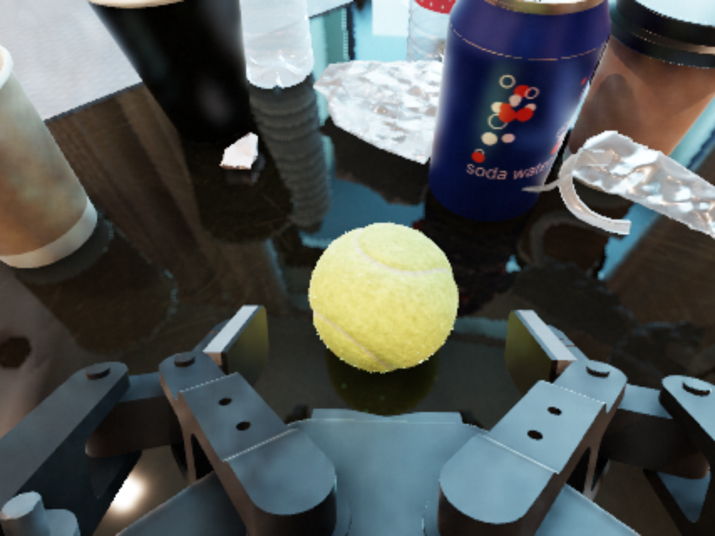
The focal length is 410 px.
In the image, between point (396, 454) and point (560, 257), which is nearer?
point (396, 454)

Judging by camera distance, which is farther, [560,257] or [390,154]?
[390,154]

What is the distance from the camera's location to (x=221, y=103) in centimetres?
26.8

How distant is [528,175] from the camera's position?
20.2 cm

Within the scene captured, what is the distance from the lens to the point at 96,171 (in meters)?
0.278

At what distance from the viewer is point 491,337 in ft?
0.643

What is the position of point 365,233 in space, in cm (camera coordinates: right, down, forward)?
(0.3, -1.3, 15.9)

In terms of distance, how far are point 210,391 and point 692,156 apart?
0.322 metres

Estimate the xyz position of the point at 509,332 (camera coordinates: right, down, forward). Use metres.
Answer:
(0.052, 0.022, 0.140)

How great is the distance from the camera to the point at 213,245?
0.776ft

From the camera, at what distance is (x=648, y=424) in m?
0.090

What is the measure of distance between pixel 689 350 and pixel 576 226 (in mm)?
82

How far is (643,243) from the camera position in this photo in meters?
0.225

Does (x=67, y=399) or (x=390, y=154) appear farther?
(x=390, y=154)

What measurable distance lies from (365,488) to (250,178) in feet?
0.768

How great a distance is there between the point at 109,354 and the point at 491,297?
0.624 feet

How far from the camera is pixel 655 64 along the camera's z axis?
0.187m
